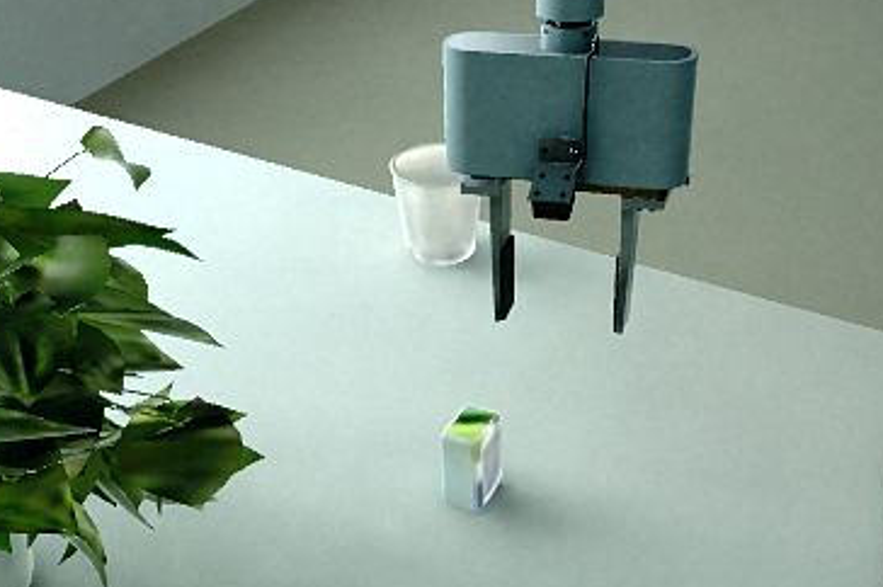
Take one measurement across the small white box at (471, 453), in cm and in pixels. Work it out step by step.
Real size: about 7.3 cm
Endpoints: (471, 405), (471, 509)
Apparent size = 509 - 405 = 104 px
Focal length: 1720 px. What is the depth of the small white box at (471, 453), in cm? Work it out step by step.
Depth = focal length * real size / apparent size = 1720 * 7.3 / 104 = 120.7 cm
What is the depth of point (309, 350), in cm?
138.7
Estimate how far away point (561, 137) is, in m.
1.077
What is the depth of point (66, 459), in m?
1.024
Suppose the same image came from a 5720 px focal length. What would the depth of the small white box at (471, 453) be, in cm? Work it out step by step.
Depth = focal length * real size / apparent size = 5720 * 7.3 / 104 = 401.5 cm
